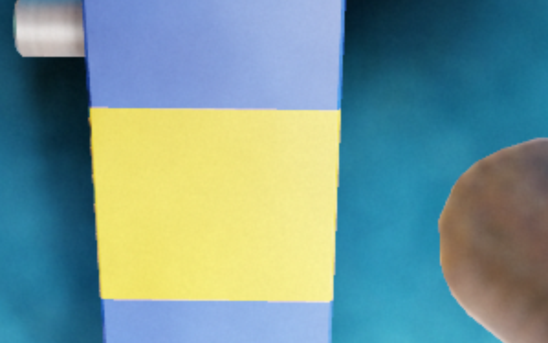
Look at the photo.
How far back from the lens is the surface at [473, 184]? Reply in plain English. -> Approximately 8.4 cm.
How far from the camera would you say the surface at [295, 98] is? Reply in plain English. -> Estimated at 8.6 cm.
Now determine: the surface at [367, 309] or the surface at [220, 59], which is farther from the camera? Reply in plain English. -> The surface at [367, 309].
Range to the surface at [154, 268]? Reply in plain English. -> It's roughly 9.3 cm from the lens.
